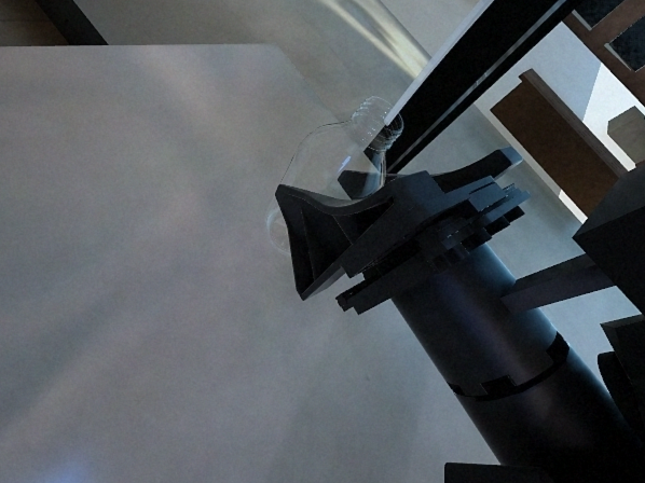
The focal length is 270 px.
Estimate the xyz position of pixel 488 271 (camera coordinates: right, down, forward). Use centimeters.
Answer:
(7.3, 1.3, 12.0)

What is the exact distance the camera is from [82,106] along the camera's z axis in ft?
0.722

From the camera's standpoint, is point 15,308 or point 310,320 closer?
point 15,308

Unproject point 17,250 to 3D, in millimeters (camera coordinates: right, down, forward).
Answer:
(-192, 5, 165)

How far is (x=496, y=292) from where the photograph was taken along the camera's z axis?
0.381ft

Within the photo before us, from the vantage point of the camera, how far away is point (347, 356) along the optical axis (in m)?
0.233

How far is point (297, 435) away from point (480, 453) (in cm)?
18.5

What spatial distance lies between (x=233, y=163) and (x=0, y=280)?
180mm

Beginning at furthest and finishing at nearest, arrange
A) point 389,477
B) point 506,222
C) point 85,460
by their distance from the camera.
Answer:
point 389,477 > point 85,460 > point 506,222

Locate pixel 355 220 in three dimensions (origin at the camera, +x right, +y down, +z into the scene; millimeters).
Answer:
(14, -10, 118)

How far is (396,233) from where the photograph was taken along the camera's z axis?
0.299ft

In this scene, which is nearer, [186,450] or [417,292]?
[417,292]

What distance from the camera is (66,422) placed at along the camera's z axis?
14.5cm

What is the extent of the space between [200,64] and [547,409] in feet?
1.312

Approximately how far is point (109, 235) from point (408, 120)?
342 mm

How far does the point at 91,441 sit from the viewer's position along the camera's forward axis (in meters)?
0.146

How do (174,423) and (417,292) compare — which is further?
(174,423)

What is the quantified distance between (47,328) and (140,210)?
93 millimetres

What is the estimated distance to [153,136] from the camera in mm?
237

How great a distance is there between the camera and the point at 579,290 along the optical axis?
0.094 metres

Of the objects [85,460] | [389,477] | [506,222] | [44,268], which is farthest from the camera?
[389,477]

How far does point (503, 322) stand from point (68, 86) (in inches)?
13.85

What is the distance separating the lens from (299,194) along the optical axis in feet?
0.529
